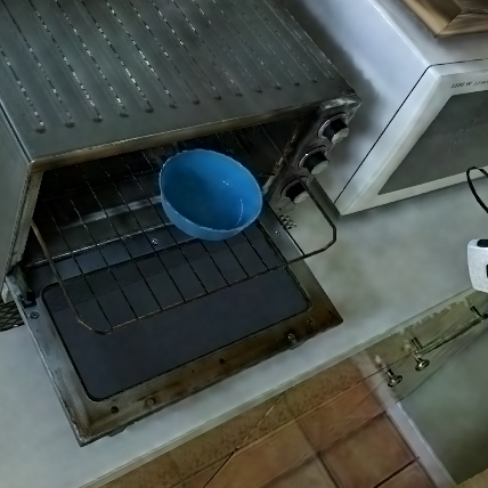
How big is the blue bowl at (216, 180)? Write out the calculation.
Actual size ≈ 11.2 cm
Opposite edges: (171, 156), (243, 229)
Apparent size = sqrt((243 - 171)^2 + (229 - 156)^2) = 103 px
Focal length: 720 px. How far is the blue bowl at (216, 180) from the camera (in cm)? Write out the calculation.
Distance from the camera = focal length * actual size / apparent size = 720 * 11.2 / 103 = 78.3 cm
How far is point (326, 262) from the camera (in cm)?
102.8
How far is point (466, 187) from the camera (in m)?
1.269
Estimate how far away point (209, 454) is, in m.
0.958
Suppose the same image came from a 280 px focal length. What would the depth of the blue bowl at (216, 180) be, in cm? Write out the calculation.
Distance from the camera = focal length * actual size / apparent size = 280 * 11.2 / 103 = 30.4 cm
